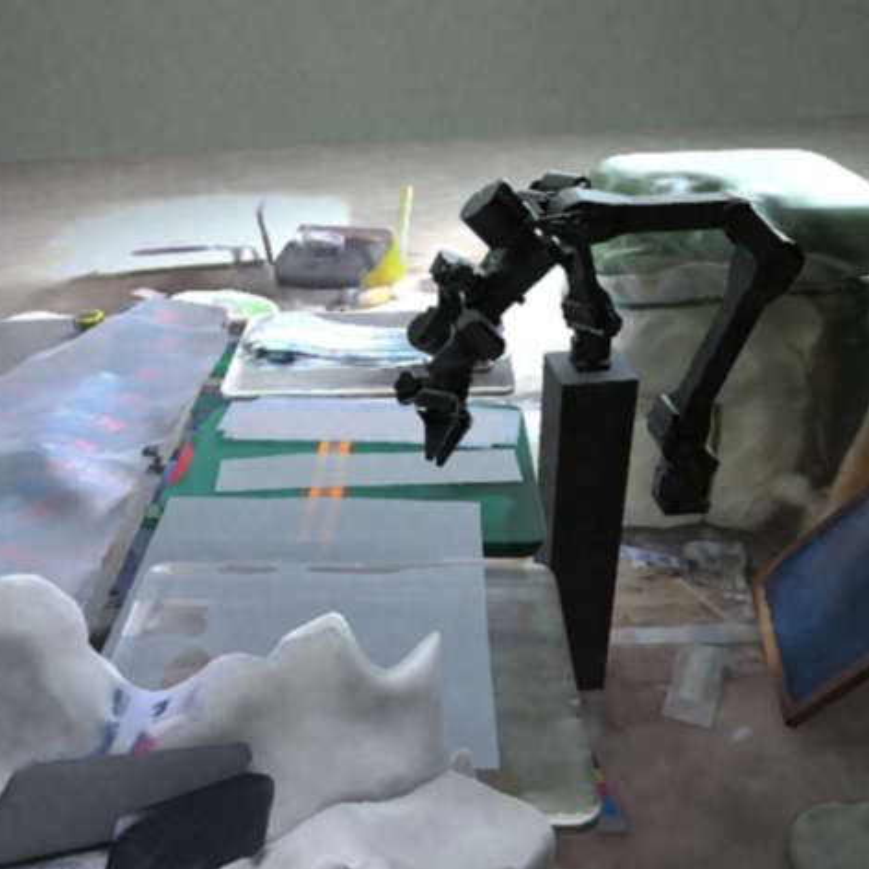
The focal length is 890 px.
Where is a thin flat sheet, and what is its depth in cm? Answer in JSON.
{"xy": [486, 463], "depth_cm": 143.2}
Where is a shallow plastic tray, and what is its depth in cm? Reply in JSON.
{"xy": [560, 787], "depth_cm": 90.3}
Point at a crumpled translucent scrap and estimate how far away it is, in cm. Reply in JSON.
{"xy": [704, 560], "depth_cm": 235.9}
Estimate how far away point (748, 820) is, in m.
1.726
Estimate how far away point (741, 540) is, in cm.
240.4
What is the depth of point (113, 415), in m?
1.659
